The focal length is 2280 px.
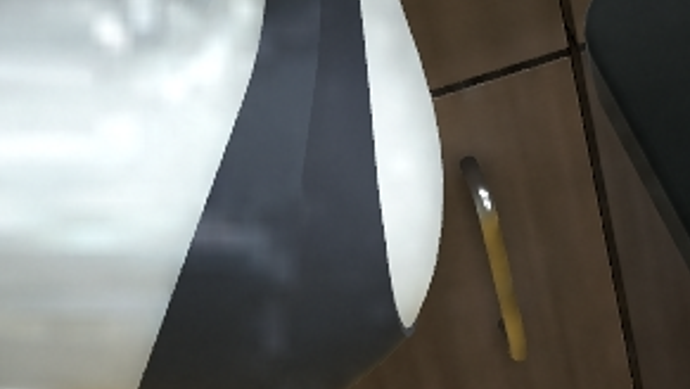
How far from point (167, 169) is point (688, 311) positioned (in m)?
0.693

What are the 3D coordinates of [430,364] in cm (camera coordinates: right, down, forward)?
(4.0, 8.0, 108.3)

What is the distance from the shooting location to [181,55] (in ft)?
1.442

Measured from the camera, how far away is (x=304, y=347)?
45.0 cm

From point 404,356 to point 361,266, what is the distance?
63.1 cm

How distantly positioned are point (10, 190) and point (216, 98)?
0.144 feet

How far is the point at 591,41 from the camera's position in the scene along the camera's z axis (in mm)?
720

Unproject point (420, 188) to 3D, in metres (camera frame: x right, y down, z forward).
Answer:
(0.015, -0.001, 0.464)

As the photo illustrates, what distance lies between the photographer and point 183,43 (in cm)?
44.0

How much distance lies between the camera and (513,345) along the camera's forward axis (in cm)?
104.4

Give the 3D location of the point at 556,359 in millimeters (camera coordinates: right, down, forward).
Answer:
(102, 80, 1100)

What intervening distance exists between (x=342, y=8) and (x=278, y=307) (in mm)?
59

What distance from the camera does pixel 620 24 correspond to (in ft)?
2.371

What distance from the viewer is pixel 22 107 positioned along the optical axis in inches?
17.52

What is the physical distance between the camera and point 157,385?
1.517ft

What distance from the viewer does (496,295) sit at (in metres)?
1.066
